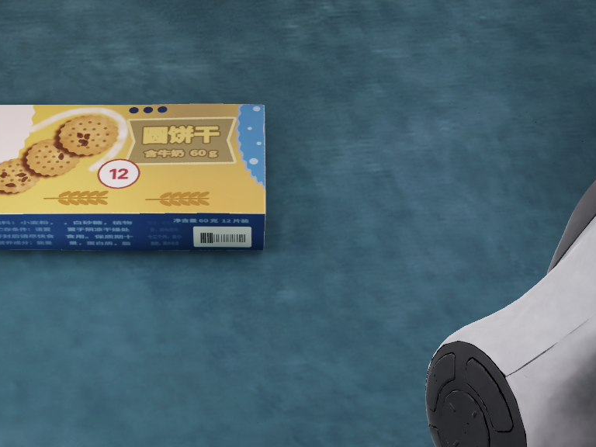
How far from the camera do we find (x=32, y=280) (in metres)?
0.869

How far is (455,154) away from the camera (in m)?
0.943

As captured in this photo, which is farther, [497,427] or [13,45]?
[13,45]

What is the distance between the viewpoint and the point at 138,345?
84.2cm

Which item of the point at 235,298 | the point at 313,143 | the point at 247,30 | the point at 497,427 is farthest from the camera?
the point at 247,30

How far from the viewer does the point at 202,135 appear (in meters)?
0.906

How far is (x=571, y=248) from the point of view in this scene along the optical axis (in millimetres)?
642

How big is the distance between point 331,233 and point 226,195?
0.065 m

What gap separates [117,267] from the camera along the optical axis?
877 millimetres

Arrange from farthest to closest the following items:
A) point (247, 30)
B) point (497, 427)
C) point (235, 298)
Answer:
point (247, 30), point (235, 298), point (497, 427)

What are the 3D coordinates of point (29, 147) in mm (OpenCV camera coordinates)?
(-148, -42, 897)

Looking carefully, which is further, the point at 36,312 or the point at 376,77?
the point at 376,77

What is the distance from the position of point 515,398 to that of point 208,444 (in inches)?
8.98

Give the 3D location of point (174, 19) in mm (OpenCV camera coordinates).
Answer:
(-77, -127, 1016)

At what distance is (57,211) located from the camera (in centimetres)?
86.4

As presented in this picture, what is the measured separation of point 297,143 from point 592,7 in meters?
0.226

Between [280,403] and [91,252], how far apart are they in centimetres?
14.2

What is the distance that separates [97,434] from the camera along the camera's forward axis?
804mm

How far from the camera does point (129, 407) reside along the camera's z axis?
2.675ft

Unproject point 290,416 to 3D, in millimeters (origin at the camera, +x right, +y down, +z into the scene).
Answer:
(-4, 96, 815)

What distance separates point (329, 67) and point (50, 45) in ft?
0.558

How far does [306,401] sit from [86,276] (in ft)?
0.464

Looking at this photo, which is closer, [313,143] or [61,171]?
[61,171]
